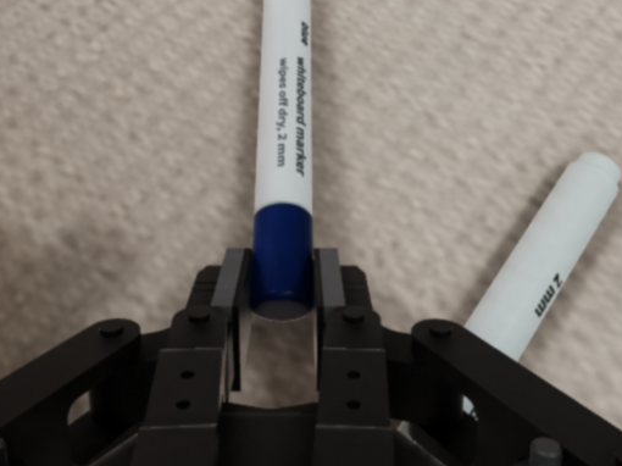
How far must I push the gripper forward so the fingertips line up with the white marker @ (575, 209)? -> 0.9 in.
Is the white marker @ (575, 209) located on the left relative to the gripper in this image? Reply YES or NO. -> NO.
